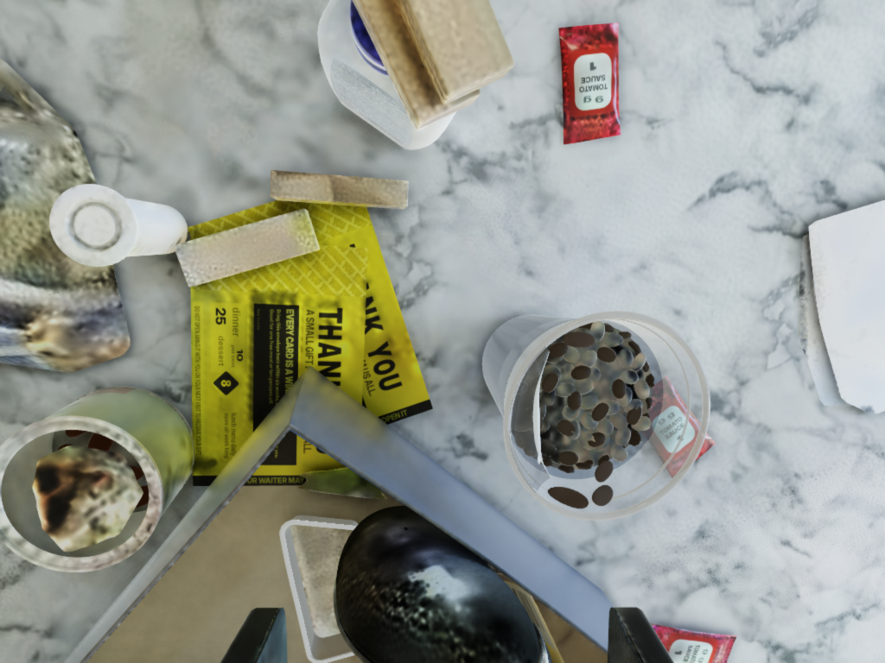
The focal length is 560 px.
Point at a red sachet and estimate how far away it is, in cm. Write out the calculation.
Pixel: (594, 76)
Opposite edges: (588, 25), (593, 139)
Apparent size = √((593 − 588)² + (139 − 25)²) = 114 px
Physical size ≈ 6.7 cm
Distance from the camera = focal length × physical size / apparent size = 560 × 6.7 / 114 = 32.9 cm
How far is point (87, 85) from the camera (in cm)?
30.7
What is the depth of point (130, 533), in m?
0.318
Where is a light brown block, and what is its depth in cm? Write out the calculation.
Pixel: (448, 38)
Opposite edges: (418, 53), (496, 18)
Apparent size = √((496 − 418)² + (53 − 18)²) = 85 px
Physical size ≈ 2.7 cm
Distance from the camera = focal length × physical size / apparent size = 560 × 2.7 / 85 = 17.8 cm
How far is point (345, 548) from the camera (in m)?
0.297
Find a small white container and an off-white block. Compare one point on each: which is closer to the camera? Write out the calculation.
Small white container: at (113, 227), depth ≈ 24.3 cm
Off-white block: at (295, 236), depth ≈ 31.7 cm
Compare the depths: 24.3 < 31.7
Closer to the camera: small white container
